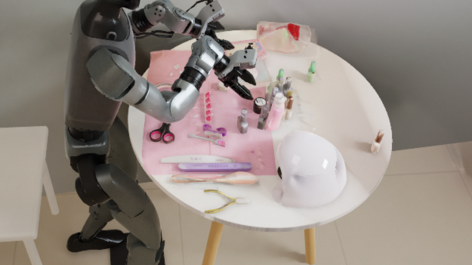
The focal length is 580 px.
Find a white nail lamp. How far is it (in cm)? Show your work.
Location: (306, 158)
Edge pixels: (309, 132), (314, 206)
Size in the image = sqrt((314 - 309)**2 + (206 - 132)**2) = 74 px
Actual size ~ 17.9 cm
Distance from the camera = focal length * actual size / size in the image = 580 * 17.9 / 74 = 140.3 cm
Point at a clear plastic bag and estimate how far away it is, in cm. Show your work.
Location: (291, 33)
Edge pixels: (285, 55), (287, 22)
Size in the image = sqrt((287 - 285)**2 + (55 - 22)**2) = 33 px
Actual size ~ 10.3 cm
Distance from the camera = focal length * actual size / size in the image = 580 * 10.3 / 33 = 181.0 cm
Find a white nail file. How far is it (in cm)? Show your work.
Location: (208, 158)
Edge pixels: (160, 159), (233, 158)
Size in the image = sqrt((233 - 160)**2 + (159 - 158)**2) = 73 px
Actual size ~ 18.3 cm
Distance from the camera = focal length * actual size / size in the image = 580 * 18.3 / 73 = 145.4 cm
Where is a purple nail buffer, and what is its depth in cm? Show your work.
Location: (230, 166)
Edge pixels: (178, 167), (252, 166)
Size in the image = sqrt((252 - 178)**2 + (167 - 166)**2) = 74 px
Actual size ~ 18.2 cm
Distance from the camera = focal length * actual size / size in the image = 580 * 18.2 / 74 = 142.6 cm
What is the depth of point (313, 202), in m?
1.375
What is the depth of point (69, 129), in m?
1.517
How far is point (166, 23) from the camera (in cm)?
154.8
